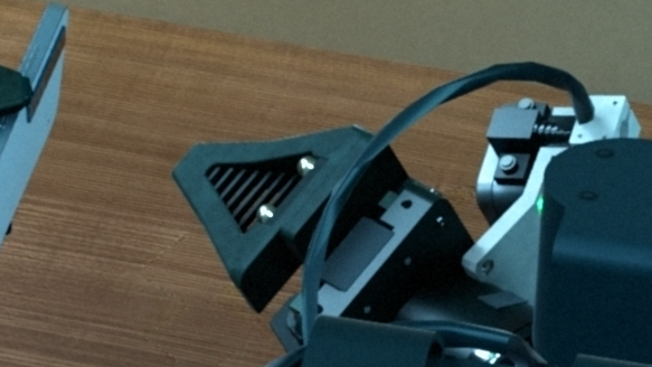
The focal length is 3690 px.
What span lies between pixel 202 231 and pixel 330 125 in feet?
0.296

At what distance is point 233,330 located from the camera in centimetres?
155.0

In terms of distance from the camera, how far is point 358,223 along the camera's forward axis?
1199mm

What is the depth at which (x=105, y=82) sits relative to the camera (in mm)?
1680

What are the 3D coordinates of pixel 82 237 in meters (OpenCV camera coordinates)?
(-0.106, 0.024, 1.597)

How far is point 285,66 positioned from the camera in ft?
5.536

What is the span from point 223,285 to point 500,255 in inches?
14.71

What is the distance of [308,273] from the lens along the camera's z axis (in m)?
1.124

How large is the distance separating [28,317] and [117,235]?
0.063 m

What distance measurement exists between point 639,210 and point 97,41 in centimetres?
63.1

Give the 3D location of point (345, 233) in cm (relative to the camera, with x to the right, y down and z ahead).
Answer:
(0.6, 1.6, 120.0)

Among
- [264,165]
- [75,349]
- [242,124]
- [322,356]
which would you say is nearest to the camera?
[322,356]

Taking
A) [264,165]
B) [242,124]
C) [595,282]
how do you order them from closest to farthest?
[595,282] < [264,165] < [242,124]

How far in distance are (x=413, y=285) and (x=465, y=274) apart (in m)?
0.022

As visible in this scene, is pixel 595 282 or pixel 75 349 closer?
pixel 595 282

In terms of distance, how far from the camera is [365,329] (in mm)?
895

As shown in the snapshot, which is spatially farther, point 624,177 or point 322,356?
point 624,177

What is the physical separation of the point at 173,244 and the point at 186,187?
35.7cm

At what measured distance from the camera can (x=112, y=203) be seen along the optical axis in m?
1.615

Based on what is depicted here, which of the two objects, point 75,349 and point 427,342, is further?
point 75,349

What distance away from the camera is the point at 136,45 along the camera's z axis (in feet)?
5.581

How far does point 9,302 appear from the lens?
5.137ft

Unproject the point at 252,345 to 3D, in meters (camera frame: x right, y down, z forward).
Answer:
(-0.031, 0.068, 1.543)
